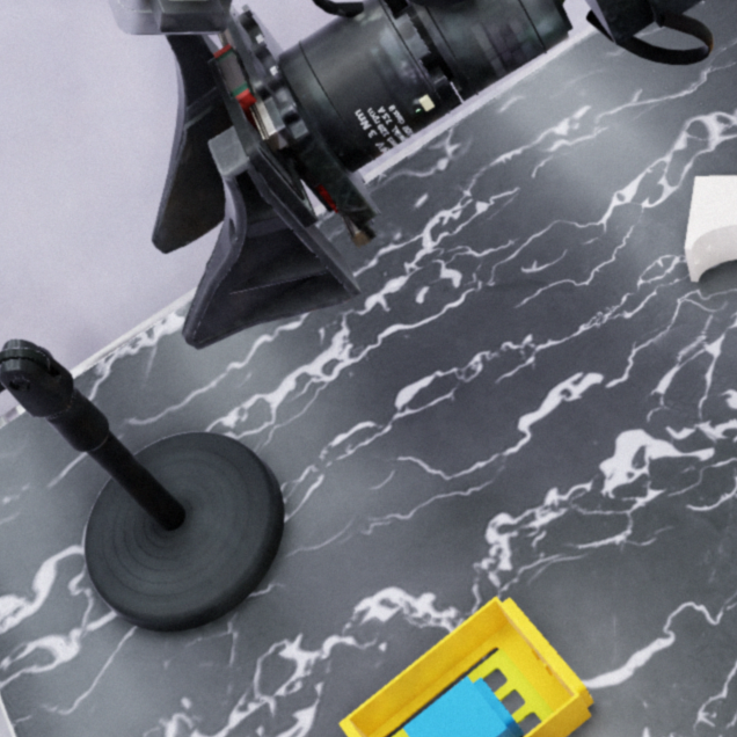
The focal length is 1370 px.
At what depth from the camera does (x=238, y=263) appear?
0.57m

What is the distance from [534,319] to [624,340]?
2.09 inches

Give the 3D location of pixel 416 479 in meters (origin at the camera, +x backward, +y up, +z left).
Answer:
(-0.739, -0.060, -0.026)

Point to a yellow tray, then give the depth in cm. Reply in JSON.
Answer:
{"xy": [526, 665], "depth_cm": 66.5}

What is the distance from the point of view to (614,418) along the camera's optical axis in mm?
721

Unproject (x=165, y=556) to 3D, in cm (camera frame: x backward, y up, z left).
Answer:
(-74.0, -10.2, 11.0)

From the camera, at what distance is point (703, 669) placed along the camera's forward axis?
641mm

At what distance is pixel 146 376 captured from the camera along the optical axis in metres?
0.83

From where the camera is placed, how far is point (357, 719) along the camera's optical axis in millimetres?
652

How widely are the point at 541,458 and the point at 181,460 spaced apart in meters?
0.20

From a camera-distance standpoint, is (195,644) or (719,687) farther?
(195,644)

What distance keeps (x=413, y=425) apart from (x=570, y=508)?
104 mm

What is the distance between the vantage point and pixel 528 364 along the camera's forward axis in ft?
2.48

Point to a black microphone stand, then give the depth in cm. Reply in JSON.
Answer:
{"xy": [160, 504], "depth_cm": 72.5}

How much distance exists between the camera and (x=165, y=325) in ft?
2.79

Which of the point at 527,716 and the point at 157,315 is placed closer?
the point at 527,716

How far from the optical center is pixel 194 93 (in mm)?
580

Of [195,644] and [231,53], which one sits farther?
[195,644]

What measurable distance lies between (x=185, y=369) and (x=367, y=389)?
0.12 metres
